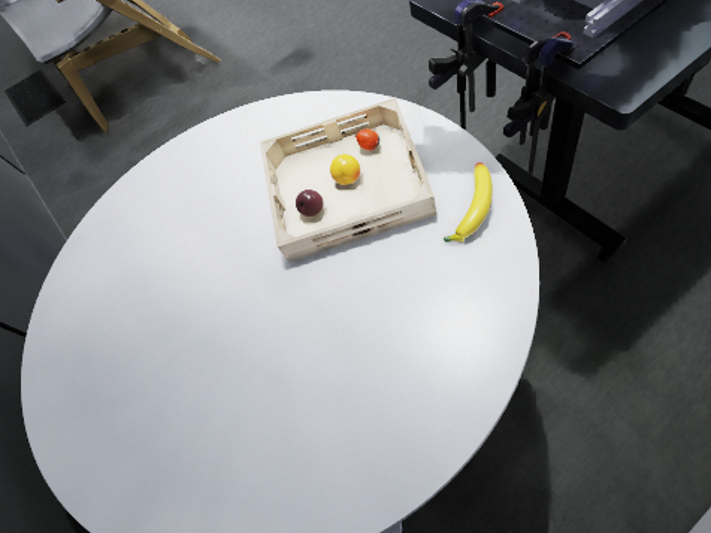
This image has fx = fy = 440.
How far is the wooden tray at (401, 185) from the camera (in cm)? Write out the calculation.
True size ≈ 30.3 cm
Edge pixels: (270, 203), (417, 155)
Apparent size = sqrt((417 - 270)^2 + (203 - 155)^2) = 155 px
Distance = focal length * true size / apparent size = 440 * 30.3 / 155 = 86.0 cm
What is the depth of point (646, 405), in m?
1.353
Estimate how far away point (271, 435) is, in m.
0.713
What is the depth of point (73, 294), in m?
0.899
